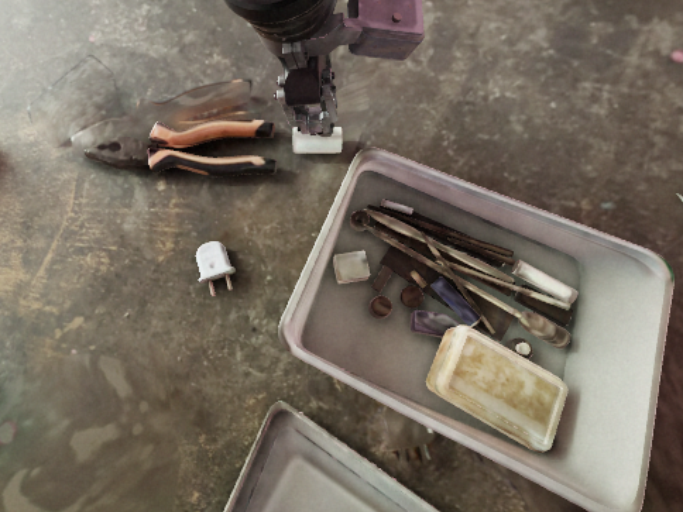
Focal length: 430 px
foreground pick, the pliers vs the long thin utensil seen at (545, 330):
the long thin utensil
